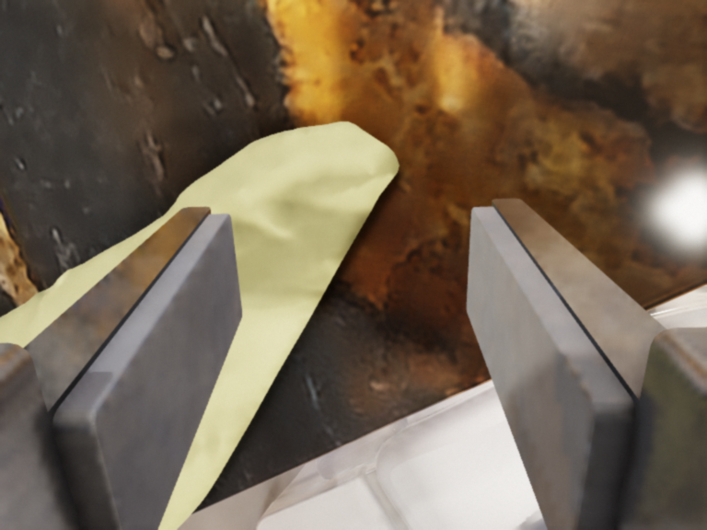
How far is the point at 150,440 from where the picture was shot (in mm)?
52

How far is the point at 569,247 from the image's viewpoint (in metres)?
0.07

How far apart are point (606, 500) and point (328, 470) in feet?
2.24

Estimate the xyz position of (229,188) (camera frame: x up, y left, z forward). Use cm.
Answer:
(2.5, 4.0, 18.5)

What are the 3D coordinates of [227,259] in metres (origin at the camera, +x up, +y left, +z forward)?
(0.001, 0.018, 0.082)

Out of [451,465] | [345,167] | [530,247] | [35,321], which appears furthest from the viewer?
[451,465]

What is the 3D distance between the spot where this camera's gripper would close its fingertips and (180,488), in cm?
16.8

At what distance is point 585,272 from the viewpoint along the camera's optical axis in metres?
0.06

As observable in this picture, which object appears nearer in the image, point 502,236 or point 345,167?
point 502,236

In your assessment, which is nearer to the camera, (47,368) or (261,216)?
(47,368)

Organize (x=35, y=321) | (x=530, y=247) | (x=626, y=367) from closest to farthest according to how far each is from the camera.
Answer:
(x=626, y=367), (x=530, y=247), (x=35, y=321)

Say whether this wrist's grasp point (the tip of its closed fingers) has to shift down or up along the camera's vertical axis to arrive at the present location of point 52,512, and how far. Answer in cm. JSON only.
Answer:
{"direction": "down", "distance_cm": 1.8}

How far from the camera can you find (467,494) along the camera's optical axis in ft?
2.00

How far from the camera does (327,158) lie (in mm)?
172

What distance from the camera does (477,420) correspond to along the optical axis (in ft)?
1.94

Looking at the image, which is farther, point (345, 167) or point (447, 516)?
point (447, 516)

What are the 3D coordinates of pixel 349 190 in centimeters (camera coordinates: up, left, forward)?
(2.2, 0.1, 17.4)

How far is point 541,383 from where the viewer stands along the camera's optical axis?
0.05 metres

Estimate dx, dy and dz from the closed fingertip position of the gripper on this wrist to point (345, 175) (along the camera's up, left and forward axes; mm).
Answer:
(27, 2, 84)

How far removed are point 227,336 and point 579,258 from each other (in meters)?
0.05

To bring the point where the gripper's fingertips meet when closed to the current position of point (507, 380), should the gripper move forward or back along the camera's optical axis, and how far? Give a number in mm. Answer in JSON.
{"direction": "back", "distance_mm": 23}

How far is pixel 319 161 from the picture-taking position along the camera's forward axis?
17.3 centimetres

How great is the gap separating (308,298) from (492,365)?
120 millimetres

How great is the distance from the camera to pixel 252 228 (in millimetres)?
188

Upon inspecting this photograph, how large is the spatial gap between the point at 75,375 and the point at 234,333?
41 millimetres
